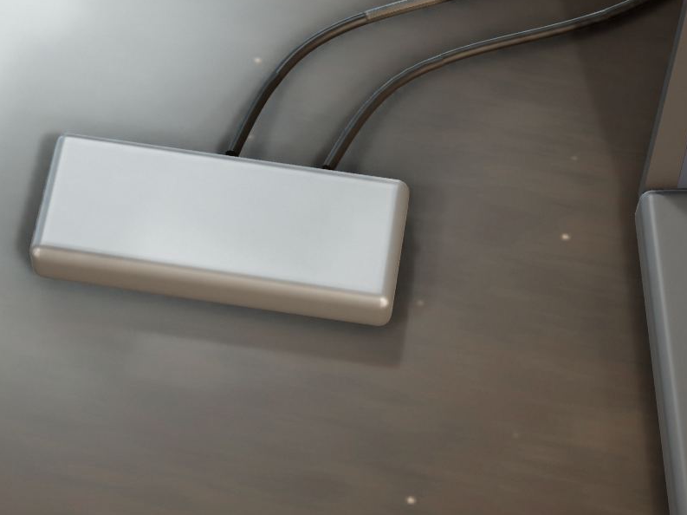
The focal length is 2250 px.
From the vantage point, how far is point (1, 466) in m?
0.65

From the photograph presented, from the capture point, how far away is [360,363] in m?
0.67

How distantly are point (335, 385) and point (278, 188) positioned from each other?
63 mm

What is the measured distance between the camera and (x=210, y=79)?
0.72 meters

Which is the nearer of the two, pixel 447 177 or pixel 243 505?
pixel 243 505

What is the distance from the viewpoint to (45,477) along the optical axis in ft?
2.14

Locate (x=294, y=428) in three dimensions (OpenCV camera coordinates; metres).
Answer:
(-0.014, 0.051, 0.662)

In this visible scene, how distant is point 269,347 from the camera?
0.68m

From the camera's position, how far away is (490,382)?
672mm

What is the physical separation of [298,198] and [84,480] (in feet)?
0.35

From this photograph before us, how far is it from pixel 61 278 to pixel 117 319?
0.02m

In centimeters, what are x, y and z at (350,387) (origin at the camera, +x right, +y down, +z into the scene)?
(0.2, 3.9, 66.9)

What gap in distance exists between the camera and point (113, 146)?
0.69 m

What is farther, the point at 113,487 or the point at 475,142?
the point at 475,142

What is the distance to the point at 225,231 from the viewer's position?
67.4 centimetres

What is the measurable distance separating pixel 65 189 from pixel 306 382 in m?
0.09
